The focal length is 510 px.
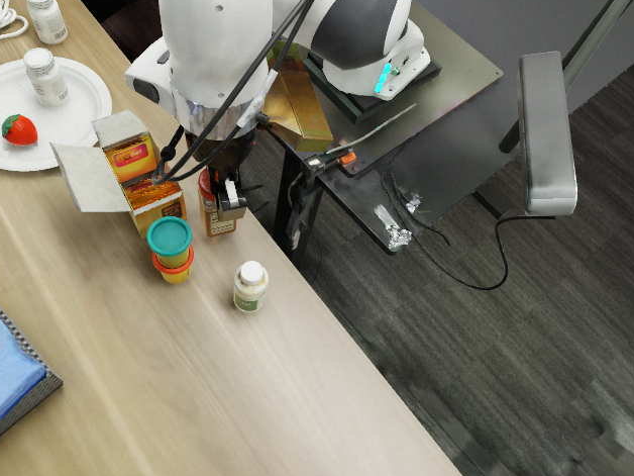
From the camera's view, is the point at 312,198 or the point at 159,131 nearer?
the point at 159,131

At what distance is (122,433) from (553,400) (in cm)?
162.0

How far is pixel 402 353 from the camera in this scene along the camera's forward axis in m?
1.79

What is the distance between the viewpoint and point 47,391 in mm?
580

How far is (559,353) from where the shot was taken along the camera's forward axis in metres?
1.88

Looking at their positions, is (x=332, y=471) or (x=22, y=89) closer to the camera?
(x=332, y=471)

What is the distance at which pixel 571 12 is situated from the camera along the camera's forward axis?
4.102 feet

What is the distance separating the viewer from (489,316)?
1.91 m

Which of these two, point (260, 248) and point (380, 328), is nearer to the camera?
point (260, 248)

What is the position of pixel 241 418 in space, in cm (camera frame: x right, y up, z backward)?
(-9.1, -21.7, -62.1)

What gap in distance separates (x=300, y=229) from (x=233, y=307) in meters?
0.43

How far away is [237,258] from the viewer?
715 mm

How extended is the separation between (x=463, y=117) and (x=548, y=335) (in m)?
1.18

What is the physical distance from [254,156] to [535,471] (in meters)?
1.49

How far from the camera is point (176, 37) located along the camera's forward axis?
0.38 metres

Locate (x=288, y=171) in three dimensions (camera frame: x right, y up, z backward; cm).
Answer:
(-6.6, 15.2, -115.9)

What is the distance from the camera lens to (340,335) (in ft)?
2.25
